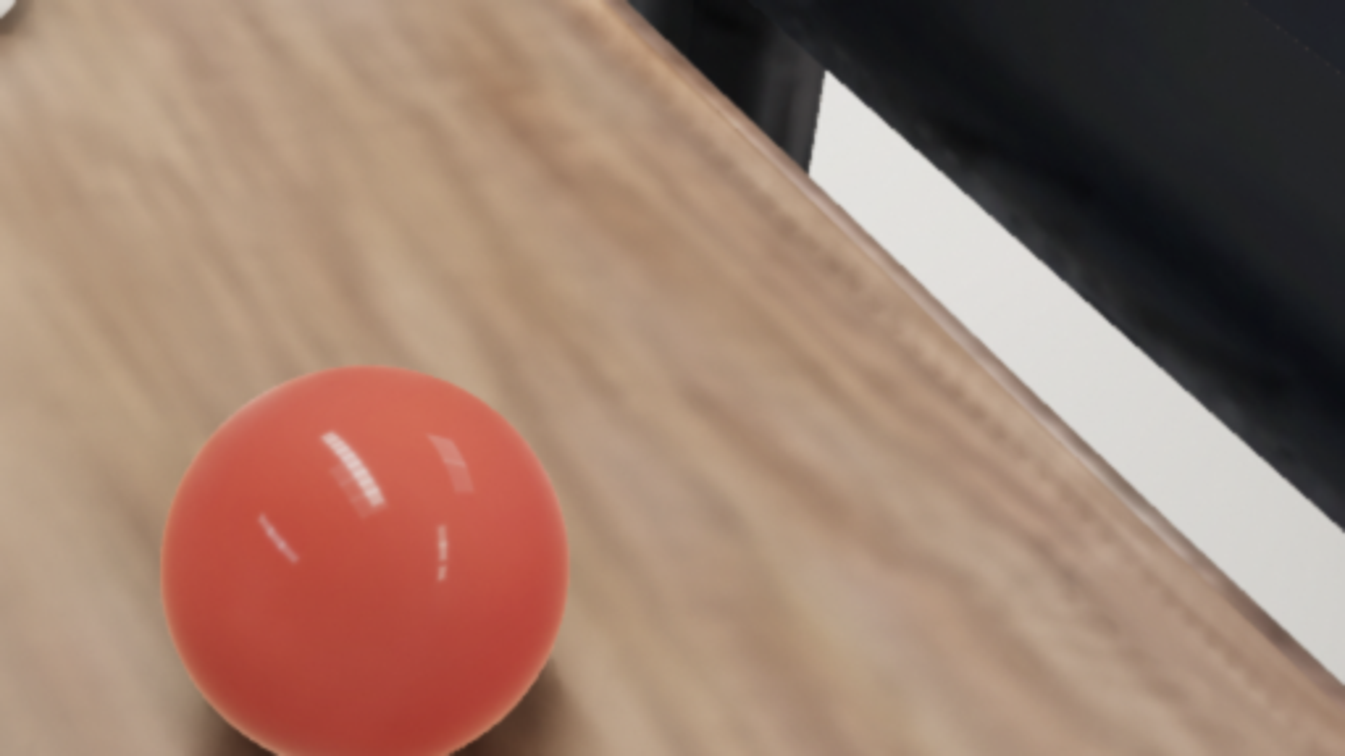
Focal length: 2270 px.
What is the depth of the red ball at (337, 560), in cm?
24.4
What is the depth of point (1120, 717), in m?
0.281
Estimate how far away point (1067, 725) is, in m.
0.279
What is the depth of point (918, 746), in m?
0.274
